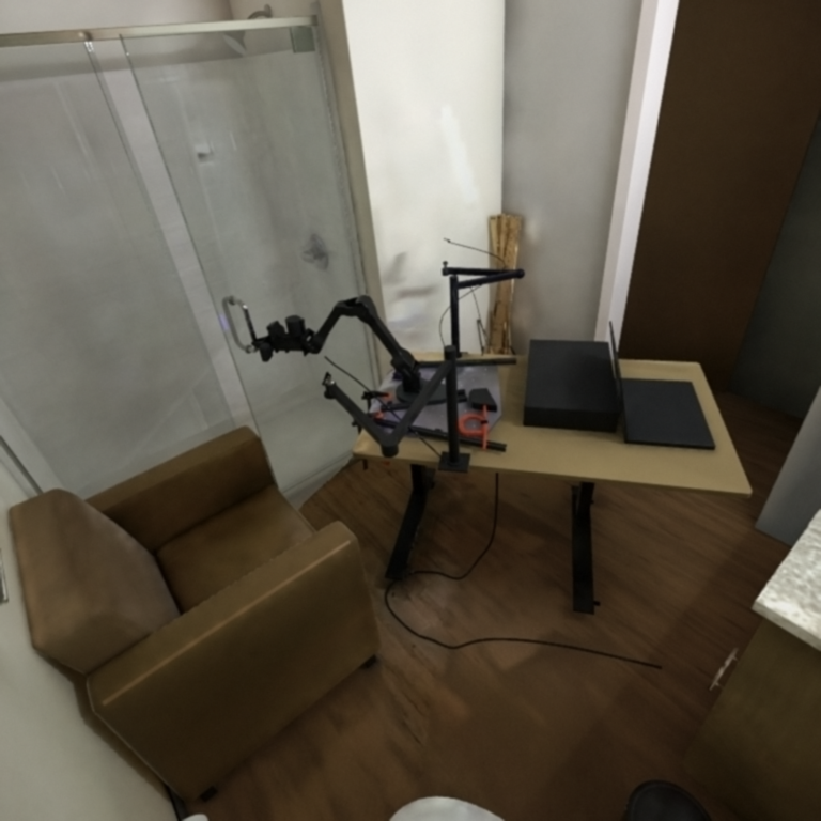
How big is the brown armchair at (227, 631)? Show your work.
Real size ≈ 97.7 cm
Endpoints: (108, 487), (297, 716)
Size in the image = √((297 − 108)² + (716 − 487)²) = 297 px
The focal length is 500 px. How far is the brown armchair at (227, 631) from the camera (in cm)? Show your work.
Distance = focal length × real size / size in the image = 500 × 97.7 / 297 = 164.5 cm
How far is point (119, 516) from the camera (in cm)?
166.4
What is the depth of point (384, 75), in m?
1.85
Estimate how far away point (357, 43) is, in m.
1.74
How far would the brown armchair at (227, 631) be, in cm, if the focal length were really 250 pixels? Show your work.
Distance = focal length × real size / size in the image = 250 × 97.7 / 297 = 82.2 cm
